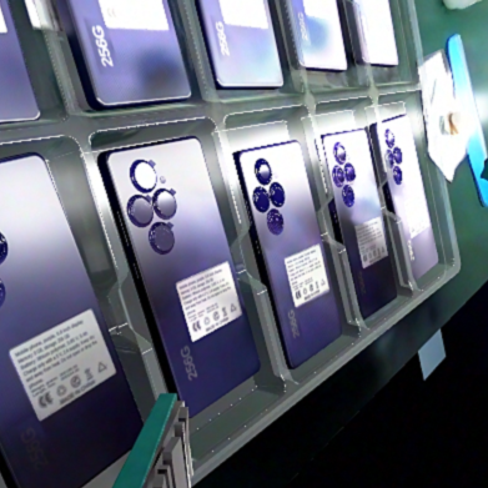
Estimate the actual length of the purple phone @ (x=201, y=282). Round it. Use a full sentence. The longest side of the purple phone @ (x=201, y=282) is approximately 16 cm.
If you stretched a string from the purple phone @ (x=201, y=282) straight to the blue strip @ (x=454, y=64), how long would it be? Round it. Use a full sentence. The direct distance between the purple phone @ (x=201, y=282) and the blue strip @ (x=454, y=64) works out to 55 cm.
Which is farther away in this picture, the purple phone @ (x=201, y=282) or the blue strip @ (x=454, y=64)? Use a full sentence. Of the purple phone @ (x=201, y=282) and the blue strip @ (x=454, y=64), the more distant from the viewpoint is the blue strip.
